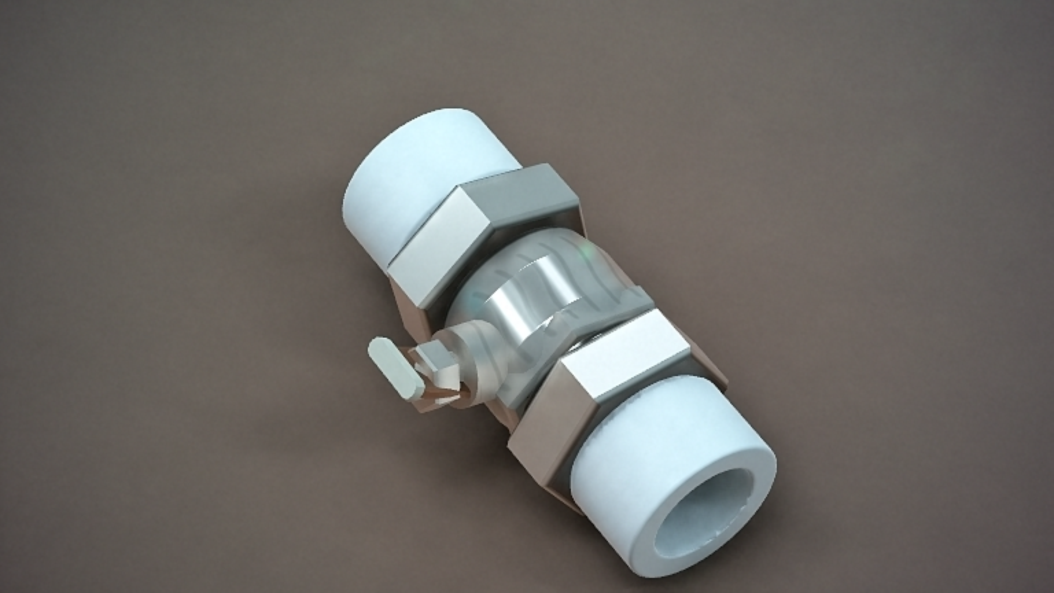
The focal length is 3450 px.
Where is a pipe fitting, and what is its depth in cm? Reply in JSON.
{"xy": [667, 487], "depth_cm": 62.9}
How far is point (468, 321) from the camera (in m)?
0.66
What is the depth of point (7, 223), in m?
0.71
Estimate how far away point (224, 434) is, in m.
0.68
